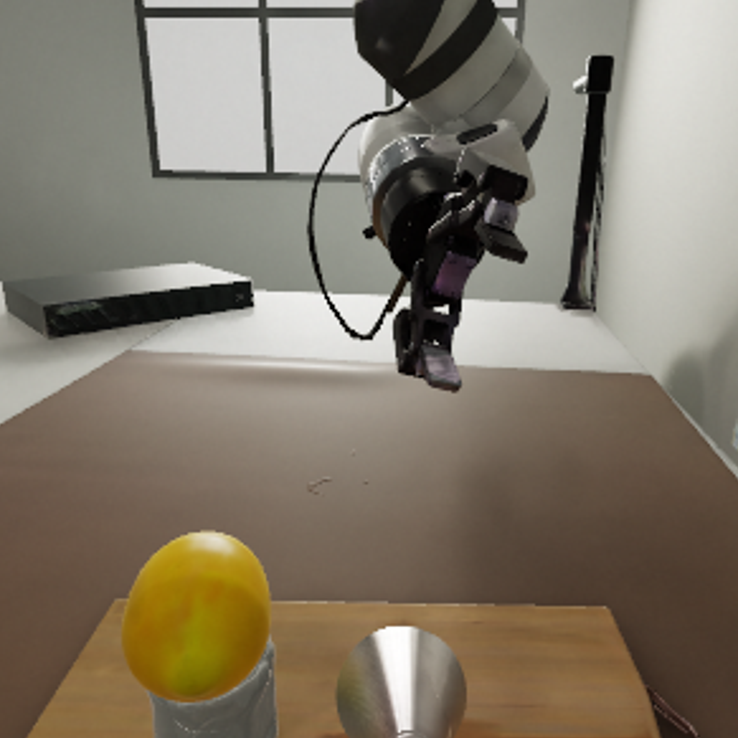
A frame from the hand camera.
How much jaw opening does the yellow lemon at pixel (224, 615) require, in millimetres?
Just about 60 mm.
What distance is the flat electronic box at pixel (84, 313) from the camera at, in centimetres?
Maybe 109.4 cm.
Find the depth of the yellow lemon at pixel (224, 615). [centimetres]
I'd estimate 26.9 cm.
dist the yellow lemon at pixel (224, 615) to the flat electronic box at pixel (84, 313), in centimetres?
Roughly 96.5 cm in a straight line.
